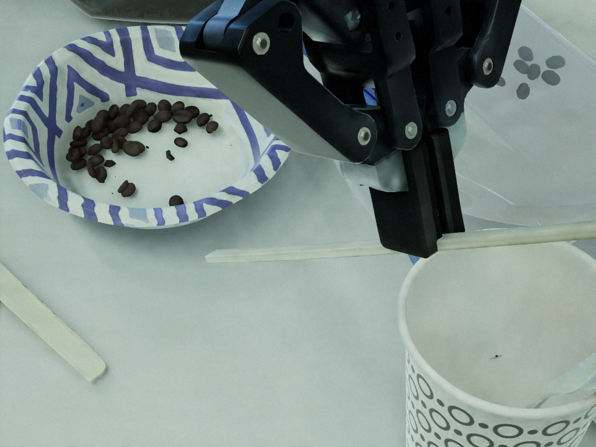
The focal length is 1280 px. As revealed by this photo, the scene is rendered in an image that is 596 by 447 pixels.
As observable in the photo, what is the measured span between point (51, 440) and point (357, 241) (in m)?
0.205

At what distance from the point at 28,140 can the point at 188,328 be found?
0.427ft

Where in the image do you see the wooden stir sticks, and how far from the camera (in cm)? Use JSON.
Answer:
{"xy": [477, 240], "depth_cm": 38.3}

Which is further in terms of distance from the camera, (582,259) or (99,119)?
(99,119)

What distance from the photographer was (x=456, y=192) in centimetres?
39.9

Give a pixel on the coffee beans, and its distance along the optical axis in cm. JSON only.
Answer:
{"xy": [164, 112], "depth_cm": 70.6}

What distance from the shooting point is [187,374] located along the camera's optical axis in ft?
1.949

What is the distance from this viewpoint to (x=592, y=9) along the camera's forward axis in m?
0.778

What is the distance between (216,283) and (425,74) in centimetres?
27.4

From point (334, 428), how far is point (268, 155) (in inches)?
5.71

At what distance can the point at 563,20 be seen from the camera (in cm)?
78.2

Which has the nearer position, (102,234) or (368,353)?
(368,353)

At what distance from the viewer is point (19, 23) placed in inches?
30.17

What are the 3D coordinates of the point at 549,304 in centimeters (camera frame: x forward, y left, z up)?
(52.0, -10.2, -3.3)

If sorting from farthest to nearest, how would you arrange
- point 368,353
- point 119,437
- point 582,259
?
1. point 368,353
2. point 119,437
3. point 582,259

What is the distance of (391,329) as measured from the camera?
0.616 meters

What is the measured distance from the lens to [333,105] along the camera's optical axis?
353mm

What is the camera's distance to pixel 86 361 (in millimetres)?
594

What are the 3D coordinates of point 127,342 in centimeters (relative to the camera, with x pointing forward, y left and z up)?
(60.6, 8.0, -5.6)

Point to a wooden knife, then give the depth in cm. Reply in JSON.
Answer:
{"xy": [44, 328], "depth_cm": 60.5}
